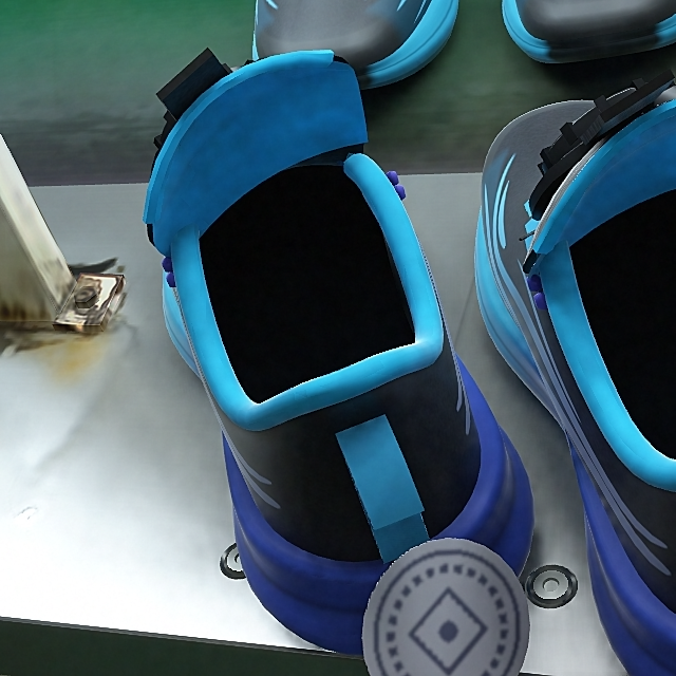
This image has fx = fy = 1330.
Input: the camera and the shoe at (317, 305) less than 100 cm apart? Answer yes or no.
Output: yes
Input: Guess how far the spot at (73, 431) is from the lens. (Unit: centimetres)
Output: 51.4 cm
Input: What's the z-distance of the spot at (582, 419) from the camera? (Unit: centimetres)
Output: 36.1 cm
Input: Say how far the spot at (73, 431) is from the shoe at (317, 305). (Unit: centimetres)
Output: 10.8 cm
Input: Distance of the spot at (26, 612) relative to the spot at (311, 455)? (Unit: centimetres)
Output: 14.9 cm
Input: Work out how far the spot at (674, 183) is from the camera's viewpoint. (Unit: centimetres)
Output: 37.9 cm
